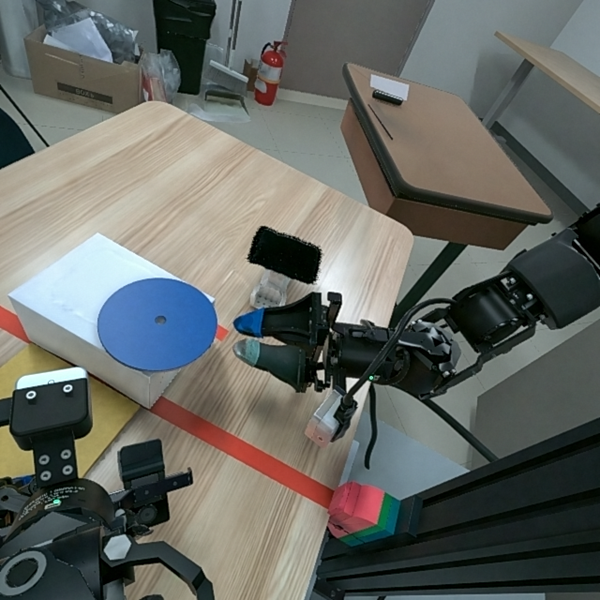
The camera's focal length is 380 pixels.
Q: Estimate the distance from the camera to point [275, 500]. Measure in cm.
A: 38.4
Q: Tell me by how much point [416, 215] is farther from the camera than point [72, 560]. Measure in cm.
A: 80.0
Q: Give me the depth of the white box at [79, 292]. Measure in cm.
A: 37.3
Q: Looking at this photo, what's the depth of the disc at [119, 314]? Measure in cm.
A: 36.6
Q: is point [380, 482] more distant from the lens than point [574, 360]
A: No.
